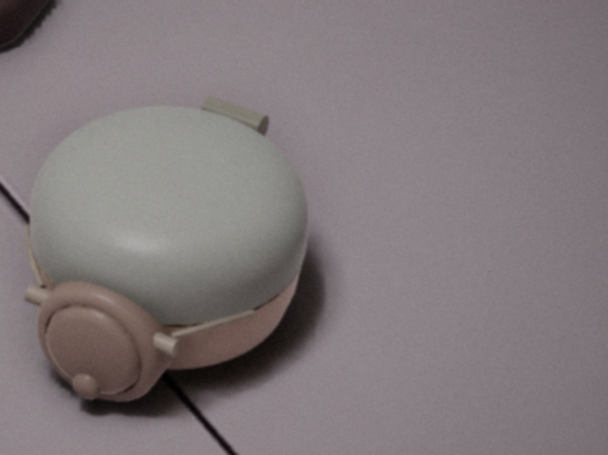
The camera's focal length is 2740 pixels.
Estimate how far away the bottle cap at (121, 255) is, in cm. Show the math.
True size ≈ 6.4 cm
Edges: (24, 296), (301, 182)
Apparent size = √((301 − 24)² + (296 − 182)²) = 300 px
Distance from the camera = focal length × true size / apparent size = 2740 × 6.4 / 300 = 58.5 cm
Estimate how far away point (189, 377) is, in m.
0.593
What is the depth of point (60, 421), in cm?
58.5
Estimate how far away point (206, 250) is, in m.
0.568
